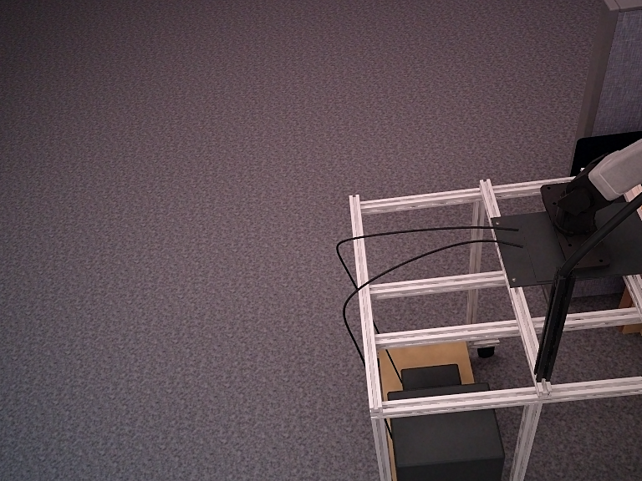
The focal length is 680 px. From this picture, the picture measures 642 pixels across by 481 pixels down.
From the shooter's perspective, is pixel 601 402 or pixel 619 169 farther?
pixel 601 402

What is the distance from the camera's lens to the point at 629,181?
101.5 centimetres

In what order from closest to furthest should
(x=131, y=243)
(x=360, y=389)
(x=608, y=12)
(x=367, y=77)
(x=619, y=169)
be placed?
(x=619, y=169)
(x=608, y=12)
(x=360, y=389)
(x=131, y=243)
(x=367, y=77)

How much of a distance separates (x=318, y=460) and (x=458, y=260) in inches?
28.56

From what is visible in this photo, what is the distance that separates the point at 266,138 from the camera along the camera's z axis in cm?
249.4

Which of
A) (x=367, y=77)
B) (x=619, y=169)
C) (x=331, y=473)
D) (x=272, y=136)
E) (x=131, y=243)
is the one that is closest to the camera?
(x=619, y=169)

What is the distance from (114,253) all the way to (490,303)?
119.3 cm

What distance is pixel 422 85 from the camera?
2.582 meters

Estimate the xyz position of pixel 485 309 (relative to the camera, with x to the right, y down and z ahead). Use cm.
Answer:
(45.7, 19.2, 188.7)

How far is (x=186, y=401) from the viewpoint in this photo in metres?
1.816

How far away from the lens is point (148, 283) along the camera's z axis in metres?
2.106

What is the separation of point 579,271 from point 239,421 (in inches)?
38.78

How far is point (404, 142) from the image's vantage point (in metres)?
2.384

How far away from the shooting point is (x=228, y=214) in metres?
2.260

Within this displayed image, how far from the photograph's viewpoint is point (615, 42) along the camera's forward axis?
1263 millimetres

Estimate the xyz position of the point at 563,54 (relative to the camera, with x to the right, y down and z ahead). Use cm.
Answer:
(92.6, -71.2, 259.7)

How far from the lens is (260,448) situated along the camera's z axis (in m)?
1.701

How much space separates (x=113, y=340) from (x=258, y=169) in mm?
782

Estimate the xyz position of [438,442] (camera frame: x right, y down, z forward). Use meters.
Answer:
(0.223, 0.384, 1.291)

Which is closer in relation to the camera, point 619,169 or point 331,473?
point 619,169

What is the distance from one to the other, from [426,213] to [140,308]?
3.062 ft

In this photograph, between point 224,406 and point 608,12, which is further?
point 224,406

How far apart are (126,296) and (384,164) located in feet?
3.119
